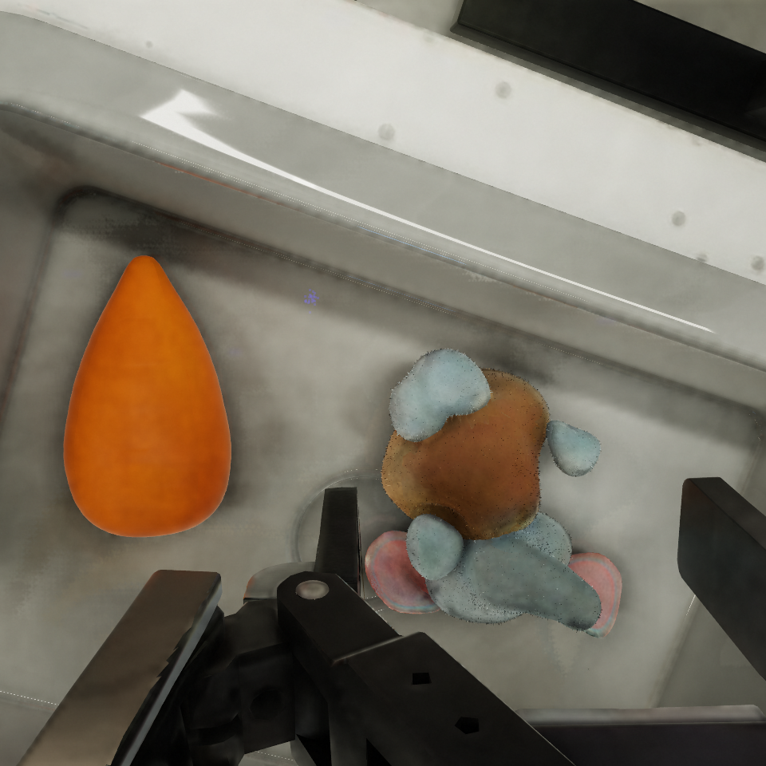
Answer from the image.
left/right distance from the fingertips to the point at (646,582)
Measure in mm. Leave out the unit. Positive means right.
55
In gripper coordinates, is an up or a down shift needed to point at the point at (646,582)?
down
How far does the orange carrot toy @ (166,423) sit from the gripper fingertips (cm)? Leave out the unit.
8.0
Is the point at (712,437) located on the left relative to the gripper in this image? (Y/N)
N
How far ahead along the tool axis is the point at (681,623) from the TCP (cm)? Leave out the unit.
5.6
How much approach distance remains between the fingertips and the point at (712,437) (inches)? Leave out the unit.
2.5
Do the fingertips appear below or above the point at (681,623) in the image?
above
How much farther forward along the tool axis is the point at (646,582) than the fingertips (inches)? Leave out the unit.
2.2
